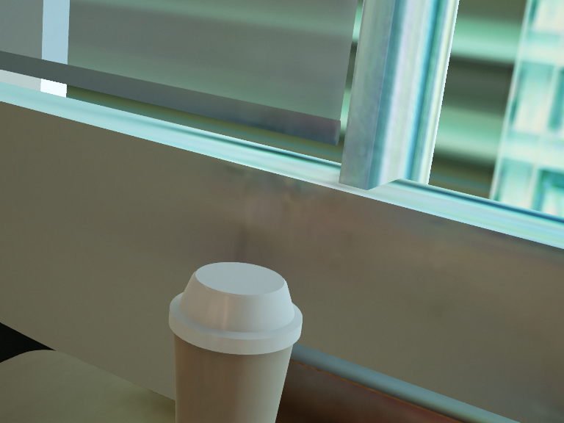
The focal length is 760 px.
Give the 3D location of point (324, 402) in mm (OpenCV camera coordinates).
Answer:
(34, 151, 600)

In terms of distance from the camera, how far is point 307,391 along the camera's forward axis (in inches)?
23.91

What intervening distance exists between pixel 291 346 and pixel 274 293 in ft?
0.137

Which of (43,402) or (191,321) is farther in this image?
(43,402)

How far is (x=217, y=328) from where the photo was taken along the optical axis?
462 mm

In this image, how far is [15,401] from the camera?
0.630m

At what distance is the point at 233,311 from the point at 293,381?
6.82 inches

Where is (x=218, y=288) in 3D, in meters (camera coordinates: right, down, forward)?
(-0.039, 0.048, 0.470)

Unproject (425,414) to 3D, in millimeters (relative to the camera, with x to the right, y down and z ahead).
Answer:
(106, 149, 558)

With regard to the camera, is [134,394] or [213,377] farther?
[134,394]

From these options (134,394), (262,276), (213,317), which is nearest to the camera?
(213,317)

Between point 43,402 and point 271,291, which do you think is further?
point 43,402

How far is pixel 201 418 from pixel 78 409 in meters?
0.190

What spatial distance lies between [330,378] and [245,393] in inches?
5.33

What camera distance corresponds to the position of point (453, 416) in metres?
0.552

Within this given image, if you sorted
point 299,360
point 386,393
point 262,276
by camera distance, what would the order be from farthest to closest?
point 299,360
point 386,393
point 262,276

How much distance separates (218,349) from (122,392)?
240 mm

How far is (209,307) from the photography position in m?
0.465

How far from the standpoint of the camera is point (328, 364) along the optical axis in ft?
1.998

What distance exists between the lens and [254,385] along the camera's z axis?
475mm

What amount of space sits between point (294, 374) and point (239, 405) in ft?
0.456

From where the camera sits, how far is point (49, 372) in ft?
2.236

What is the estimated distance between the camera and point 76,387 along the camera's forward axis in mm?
662
